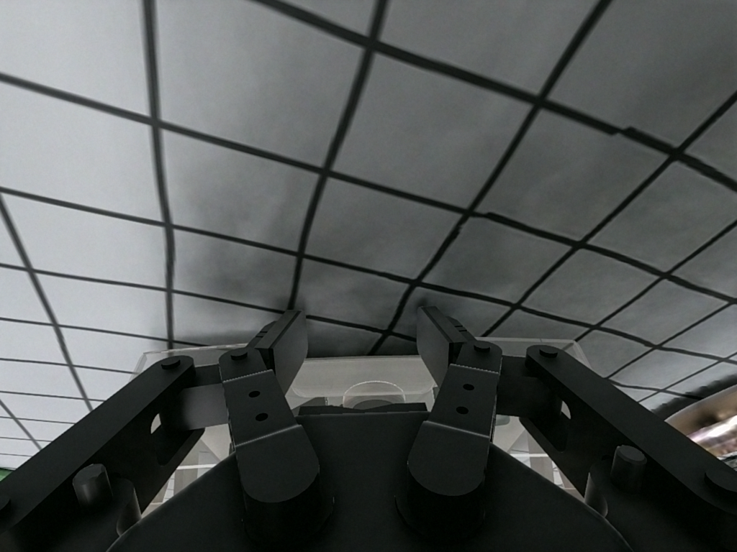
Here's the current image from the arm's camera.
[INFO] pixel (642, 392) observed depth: 222 mm
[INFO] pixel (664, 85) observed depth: 94 mm
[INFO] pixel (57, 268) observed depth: 133 mm
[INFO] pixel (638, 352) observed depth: 188 mm
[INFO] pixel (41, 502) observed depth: 61 mm
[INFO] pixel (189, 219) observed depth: 119 mm
